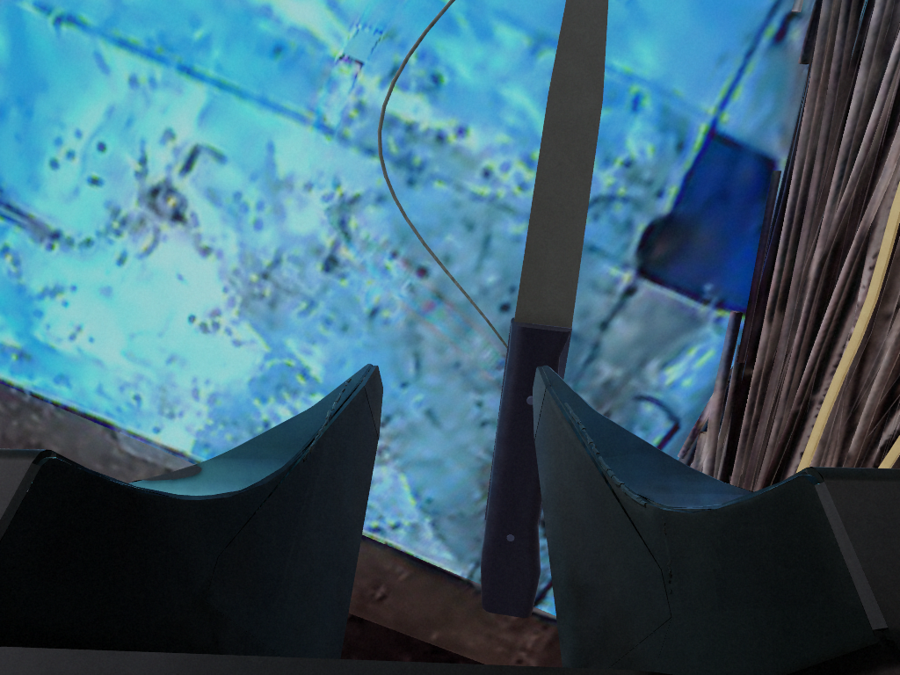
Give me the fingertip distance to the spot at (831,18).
5.7 in
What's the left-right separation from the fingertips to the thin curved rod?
1.0 in left
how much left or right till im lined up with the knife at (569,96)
1.2 in right
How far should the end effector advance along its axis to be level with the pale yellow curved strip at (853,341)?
1.1 in
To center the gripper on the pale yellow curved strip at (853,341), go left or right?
right
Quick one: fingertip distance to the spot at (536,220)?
2.5 in
